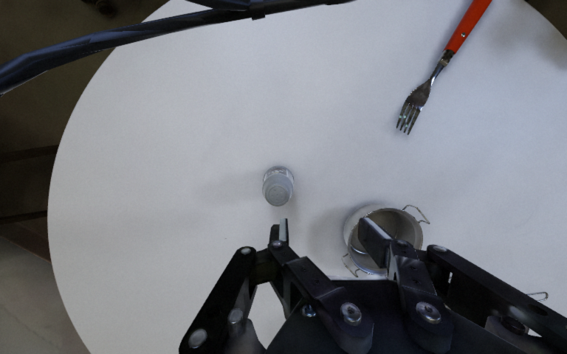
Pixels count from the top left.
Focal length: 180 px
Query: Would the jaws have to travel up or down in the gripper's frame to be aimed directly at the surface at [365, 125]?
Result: up
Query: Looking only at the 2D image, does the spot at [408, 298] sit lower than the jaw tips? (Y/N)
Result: Y
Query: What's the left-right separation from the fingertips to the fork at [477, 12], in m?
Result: 0.196 metres right
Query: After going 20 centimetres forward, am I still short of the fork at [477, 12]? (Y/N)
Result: N
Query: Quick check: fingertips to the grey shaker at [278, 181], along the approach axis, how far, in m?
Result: ~0.047 metres
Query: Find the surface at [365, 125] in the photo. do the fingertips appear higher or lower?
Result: lower
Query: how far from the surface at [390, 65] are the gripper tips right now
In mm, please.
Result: ~230 millimetres
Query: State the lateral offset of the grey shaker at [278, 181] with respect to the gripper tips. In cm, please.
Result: 3.8 centimetres left
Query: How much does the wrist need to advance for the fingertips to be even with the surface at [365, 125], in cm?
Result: ~11.3 centimetres
